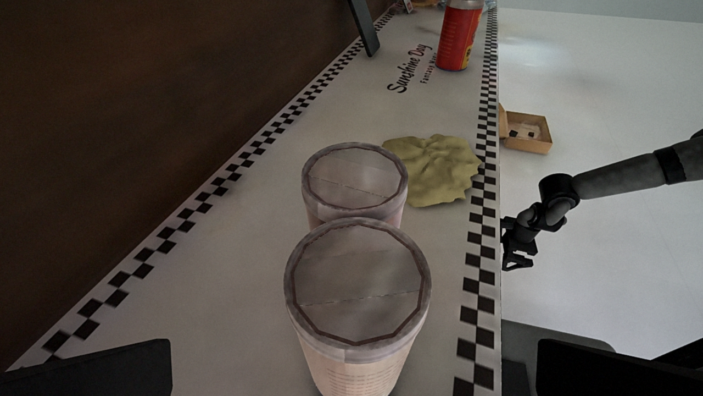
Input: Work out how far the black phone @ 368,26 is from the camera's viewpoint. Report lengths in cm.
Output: 62.3 cm.
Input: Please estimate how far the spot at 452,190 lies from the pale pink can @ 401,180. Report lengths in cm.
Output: Just about 17.3 cm.
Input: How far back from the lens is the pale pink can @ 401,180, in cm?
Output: The camera is 17.3 cm from the pale pink can @ 401,180.
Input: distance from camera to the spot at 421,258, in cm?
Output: Somewhere near 13.3 cm.
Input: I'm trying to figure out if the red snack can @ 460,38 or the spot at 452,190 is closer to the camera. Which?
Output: The spot at 452,190, by the look of it.
